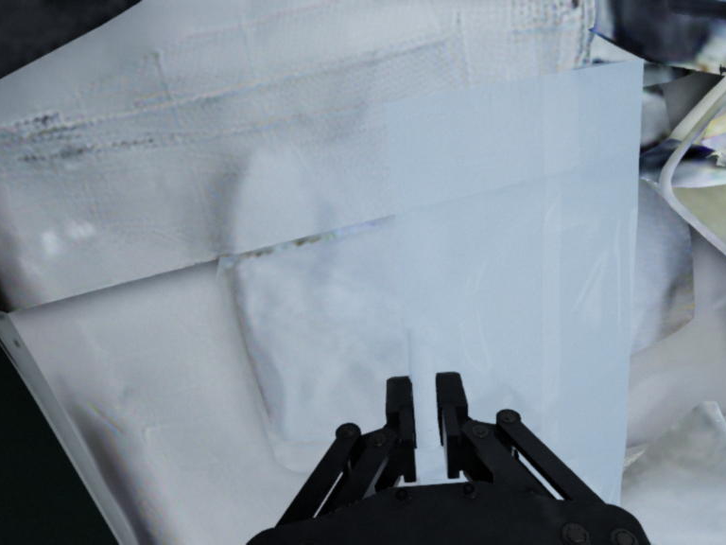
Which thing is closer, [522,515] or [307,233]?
[522,515]

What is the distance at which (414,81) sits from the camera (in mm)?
200

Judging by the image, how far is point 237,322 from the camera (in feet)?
0.806

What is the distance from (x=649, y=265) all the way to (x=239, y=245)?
0.198 metres

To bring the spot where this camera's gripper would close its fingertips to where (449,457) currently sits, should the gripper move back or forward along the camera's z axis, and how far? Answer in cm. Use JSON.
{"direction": "back", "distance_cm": 3.2}

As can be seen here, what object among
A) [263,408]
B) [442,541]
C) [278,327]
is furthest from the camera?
[263,408]

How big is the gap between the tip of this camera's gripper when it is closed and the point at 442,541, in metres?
0.069

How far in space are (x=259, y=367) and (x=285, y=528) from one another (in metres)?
0.137

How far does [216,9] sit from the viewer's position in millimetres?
196

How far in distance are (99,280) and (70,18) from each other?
0.109 meters

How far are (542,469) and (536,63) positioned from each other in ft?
0.520

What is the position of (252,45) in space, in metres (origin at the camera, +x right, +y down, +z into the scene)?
(-0.044, -0.092, 0.199)

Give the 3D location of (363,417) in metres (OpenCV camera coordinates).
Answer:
(0.001, 0.076, 0.252)

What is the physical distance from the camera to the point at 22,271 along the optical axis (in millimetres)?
234

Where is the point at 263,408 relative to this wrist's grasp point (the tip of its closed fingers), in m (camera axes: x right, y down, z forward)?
(-0.074, 0.032, 0.088)

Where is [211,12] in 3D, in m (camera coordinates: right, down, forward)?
(-0.060, -0.103, 0.197)

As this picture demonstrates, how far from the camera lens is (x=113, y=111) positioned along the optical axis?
0.690 ft

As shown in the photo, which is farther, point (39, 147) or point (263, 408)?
point (263, 408)

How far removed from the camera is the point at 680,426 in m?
0.220

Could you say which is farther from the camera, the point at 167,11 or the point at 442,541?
the point at 167,11

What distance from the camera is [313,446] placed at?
0.872 ft

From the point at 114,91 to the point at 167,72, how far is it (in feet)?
0.078

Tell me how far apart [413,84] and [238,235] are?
0.333 ft

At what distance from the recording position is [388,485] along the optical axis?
14.3 centimetres

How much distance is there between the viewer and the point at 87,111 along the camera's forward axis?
0.211 meters

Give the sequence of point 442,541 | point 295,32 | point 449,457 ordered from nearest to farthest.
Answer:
point 442,541 < point 449,457 < point 295,32

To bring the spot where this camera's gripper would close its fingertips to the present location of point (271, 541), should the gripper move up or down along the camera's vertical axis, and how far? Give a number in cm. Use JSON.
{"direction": "down", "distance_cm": 2.2}
